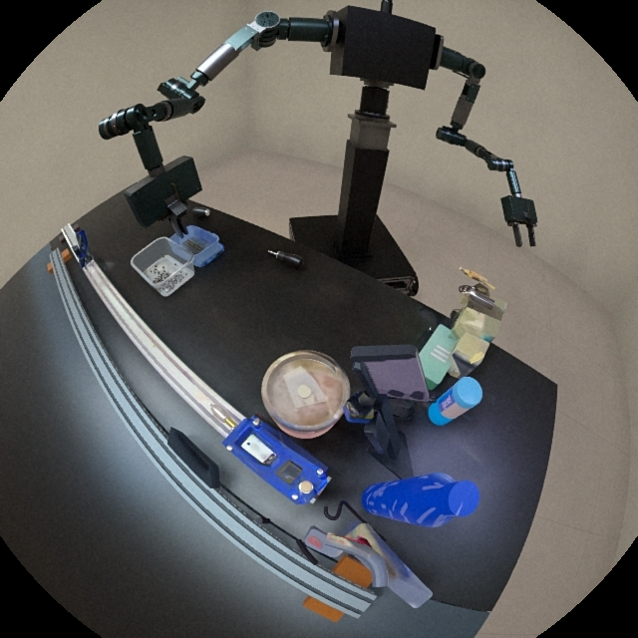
The 3D distance between the surface at (379, 52) and the clear container near (169, 248) comes to 871 millimeters.
The distance between the lens and the blue can near (466, 399) is 283 millimeters.
The camera depth at the surface at (337, 244) is 1290 millimeters.
As the crow flies, the surface at (356, 232) to the blue can near (466, 399) is 999 millimeters.
